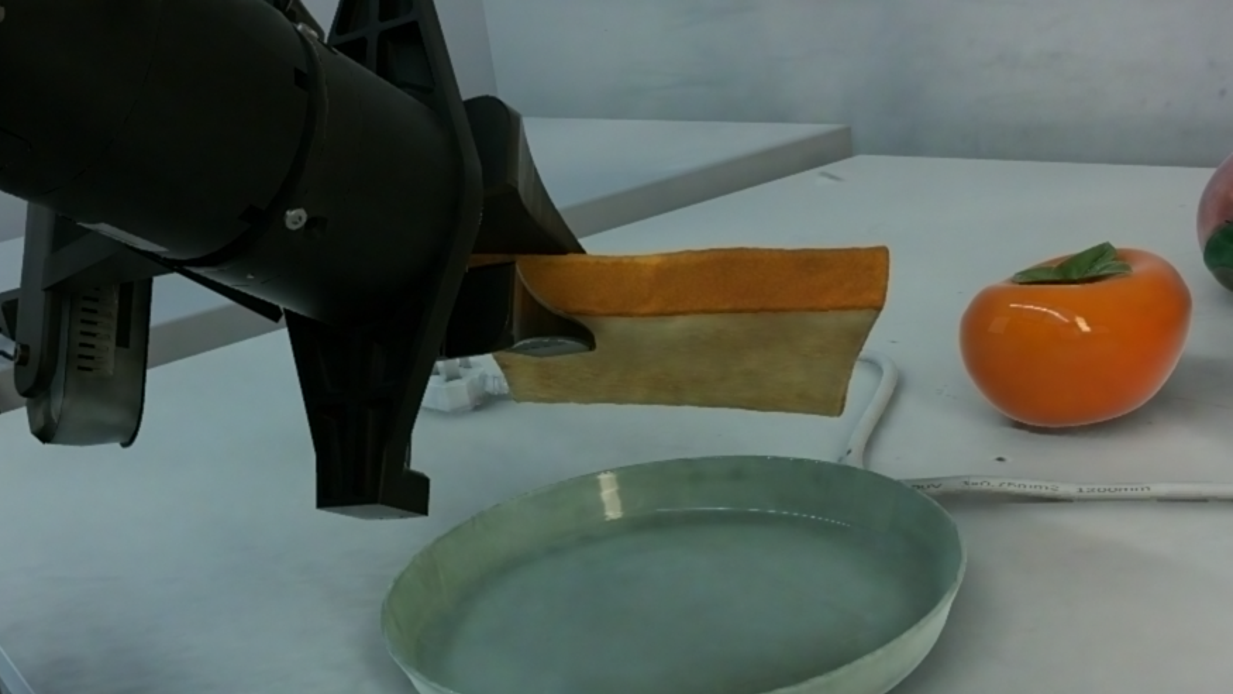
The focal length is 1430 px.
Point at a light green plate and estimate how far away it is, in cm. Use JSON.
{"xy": [643, 624], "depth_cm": 45.8}
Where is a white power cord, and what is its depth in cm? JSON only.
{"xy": [1073, 490], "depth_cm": 49.4}
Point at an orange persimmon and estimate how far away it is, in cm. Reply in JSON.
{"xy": [1089, 313], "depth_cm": 52.1}
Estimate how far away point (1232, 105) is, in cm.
90.0
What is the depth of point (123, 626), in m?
0.537
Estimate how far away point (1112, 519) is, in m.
0.480
